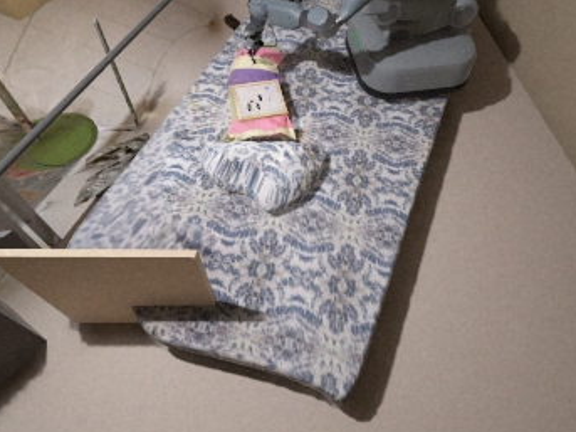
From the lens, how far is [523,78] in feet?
8.557

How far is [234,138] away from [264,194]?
353mm

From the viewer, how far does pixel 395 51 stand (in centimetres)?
209.4

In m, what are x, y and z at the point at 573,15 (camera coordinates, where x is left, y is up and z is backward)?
(-1.469, 1.033, -2.132)

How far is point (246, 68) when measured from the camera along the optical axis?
221.6 centimetres

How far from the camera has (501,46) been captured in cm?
276.2

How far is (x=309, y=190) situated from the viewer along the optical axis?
6.471ft

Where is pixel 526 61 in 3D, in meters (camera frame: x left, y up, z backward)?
(-1.447, 0.944, -2.549)

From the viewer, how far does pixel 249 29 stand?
1.965 metres

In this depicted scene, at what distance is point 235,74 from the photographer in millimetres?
2197

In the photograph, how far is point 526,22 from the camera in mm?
2485
